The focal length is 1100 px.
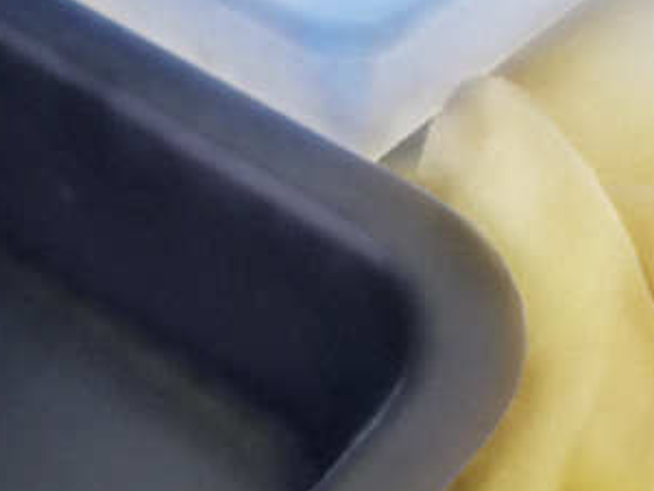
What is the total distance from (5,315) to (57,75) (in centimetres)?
5.6

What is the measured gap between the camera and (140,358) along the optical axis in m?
0.224

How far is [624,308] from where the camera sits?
0.610 ft

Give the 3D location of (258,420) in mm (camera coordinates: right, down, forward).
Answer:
(-13, 33, 210)

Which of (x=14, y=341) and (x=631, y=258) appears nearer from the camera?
(x=631, y=258)

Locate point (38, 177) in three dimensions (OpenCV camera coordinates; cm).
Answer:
(-5.8, -1.3, 22.5)

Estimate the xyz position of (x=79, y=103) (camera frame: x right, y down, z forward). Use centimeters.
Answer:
(-4.6, -2.6, 20.7)

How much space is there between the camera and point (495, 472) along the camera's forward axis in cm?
16.7

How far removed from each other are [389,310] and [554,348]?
0.092ft

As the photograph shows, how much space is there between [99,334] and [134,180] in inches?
1.56

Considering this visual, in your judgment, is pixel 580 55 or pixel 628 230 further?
pixel 580 55

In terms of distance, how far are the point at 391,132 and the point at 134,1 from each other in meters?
0.070

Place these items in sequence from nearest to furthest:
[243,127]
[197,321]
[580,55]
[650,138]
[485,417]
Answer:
1. [485,417]
2. [243,127]
3. [197,321]
4. [650,138]
5. [580,55]

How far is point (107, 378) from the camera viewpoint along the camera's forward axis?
0.729ft

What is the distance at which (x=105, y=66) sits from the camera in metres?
0.200

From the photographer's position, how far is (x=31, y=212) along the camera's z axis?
23.2cm

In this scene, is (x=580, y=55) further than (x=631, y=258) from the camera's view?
Yes

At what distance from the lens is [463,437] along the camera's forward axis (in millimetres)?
146

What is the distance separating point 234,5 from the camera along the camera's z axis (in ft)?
0.700

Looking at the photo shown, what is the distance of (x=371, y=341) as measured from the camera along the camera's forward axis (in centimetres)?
17.6

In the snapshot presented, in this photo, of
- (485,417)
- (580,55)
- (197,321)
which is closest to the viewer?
(485,417)
